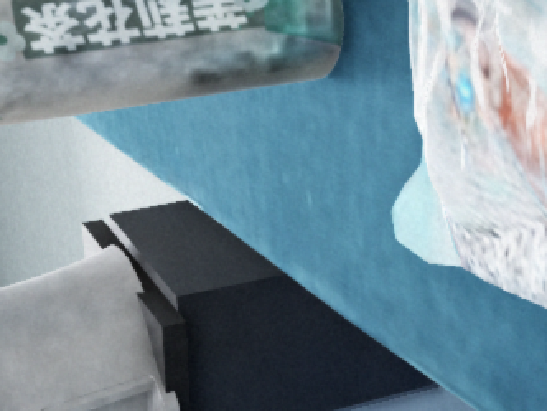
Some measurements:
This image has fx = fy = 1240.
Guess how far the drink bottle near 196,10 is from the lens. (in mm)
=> Roughly 454 millimeters.
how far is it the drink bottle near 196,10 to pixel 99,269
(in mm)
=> Roughly 375 millimeters.
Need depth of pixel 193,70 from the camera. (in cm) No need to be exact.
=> Roughly 46 centimeters.
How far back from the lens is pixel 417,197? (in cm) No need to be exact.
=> Roughly 41 centimeters.
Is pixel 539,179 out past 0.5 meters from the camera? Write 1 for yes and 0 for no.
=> 0
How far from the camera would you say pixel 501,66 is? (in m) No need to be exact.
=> Roughly 0.31 meters.
